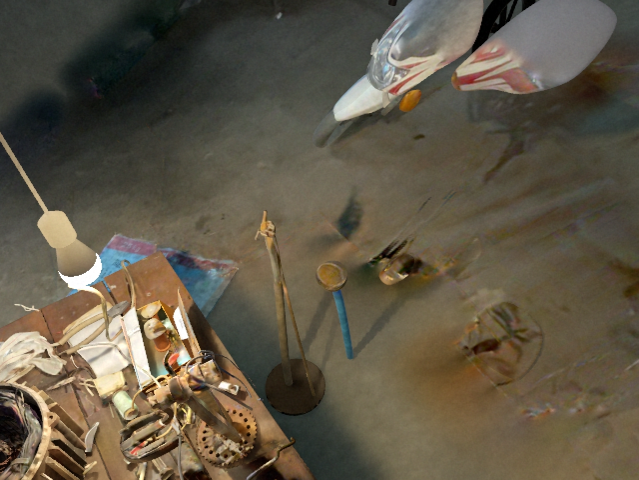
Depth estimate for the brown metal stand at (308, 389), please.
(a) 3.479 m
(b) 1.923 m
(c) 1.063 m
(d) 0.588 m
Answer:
b
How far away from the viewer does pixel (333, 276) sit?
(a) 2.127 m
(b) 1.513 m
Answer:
b
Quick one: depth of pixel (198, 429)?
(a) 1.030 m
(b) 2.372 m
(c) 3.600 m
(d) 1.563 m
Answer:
a
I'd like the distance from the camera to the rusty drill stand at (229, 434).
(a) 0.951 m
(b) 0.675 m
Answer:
a
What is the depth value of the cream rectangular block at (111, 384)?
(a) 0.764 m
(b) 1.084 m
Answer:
b
